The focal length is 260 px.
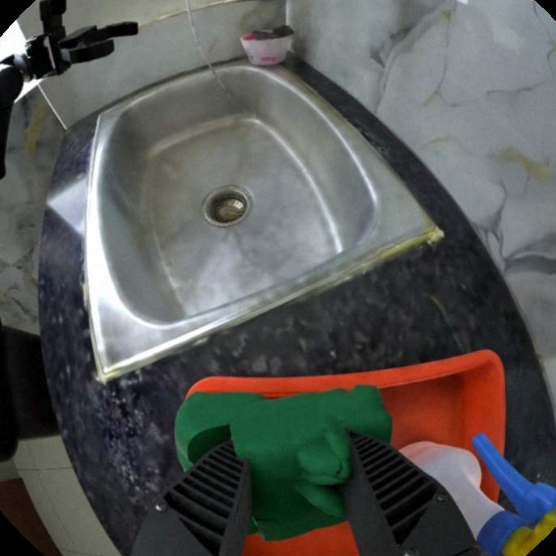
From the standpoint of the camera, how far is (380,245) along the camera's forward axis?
0.29 meters

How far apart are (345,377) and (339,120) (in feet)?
1.31

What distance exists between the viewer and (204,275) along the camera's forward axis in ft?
1.56

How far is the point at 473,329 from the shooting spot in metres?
0.24

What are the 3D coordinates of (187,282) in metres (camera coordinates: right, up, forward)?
(-0.170, -0.009, 0.462)

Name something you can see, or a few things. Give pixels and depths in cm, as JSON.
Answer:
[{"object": "green cloth", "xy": [296, 482], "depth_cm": 7.3}, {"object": "plastic tub", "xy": [263, 56], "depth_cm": 43.1}, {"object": "steel sink", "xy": [284, 149], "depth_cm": 56.6}]

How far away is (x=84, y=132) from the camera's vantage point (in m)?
0.41

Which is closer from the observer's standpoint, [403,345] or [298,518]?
[298,518]

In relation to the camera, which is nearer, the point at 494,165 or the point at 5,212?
the point at 494,165

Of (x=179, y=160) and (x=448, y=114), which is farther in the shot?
(x=179, y=160)

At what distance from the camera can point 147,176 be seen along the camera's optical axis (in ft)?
1.81

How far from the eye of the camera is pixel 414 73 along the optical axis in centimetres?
25.0

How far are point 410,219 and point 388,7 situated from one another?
13.49 inches

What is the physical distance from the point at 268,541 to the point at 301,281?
0.969 ft

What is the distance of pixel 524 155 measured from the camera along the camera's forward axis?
0.17m

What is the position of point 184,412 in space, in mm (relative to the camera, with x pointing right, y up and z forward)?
(-38, -55, 90)

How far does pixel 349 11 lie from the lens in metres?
0.26

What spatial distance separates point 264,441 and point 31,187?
92.8 centimetres
